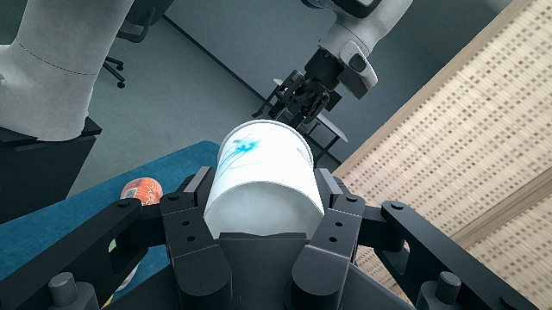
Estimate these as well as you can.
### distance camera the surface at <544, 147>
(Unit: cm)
72.4cm

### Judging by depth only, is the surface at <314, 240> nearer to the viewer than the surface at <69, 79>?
Yes

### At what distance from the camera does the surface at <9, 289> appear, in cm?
6.0cm

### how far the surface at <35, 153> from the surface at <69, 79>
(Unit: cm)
15.2cm

